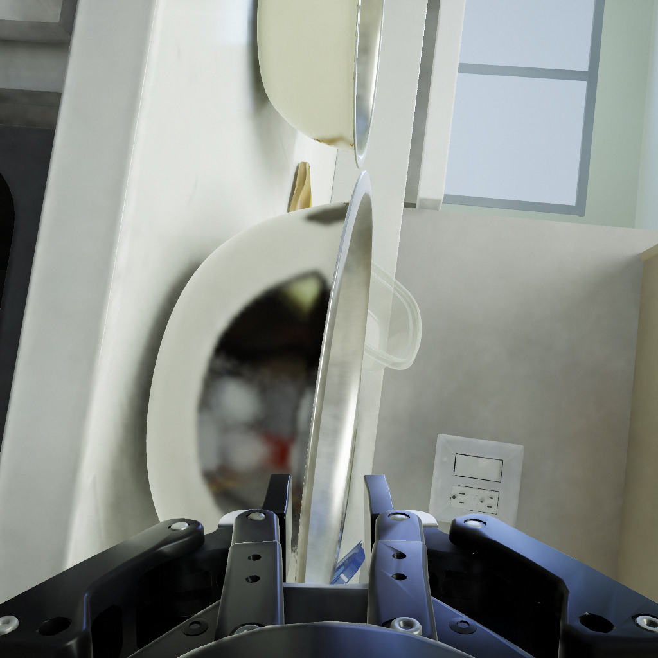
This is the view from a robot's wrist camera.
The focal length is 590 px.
Tell me: the surface at x=624, y=256 or the wooden spoon at x=302, y=193, which is nearer the camera?
the wooden spoon at x=302, y=193
The bowl at x=340, y=80 or the surface at x=257, y=159, which one's closer?
the bowl at x=340, y=80
distance the surface at x=88, y=26 and the bowl at x=340, y=80
17.2 centimetres
Is the surface at x=90, y=355 in excess of 30 centimetres from the lens?
nope
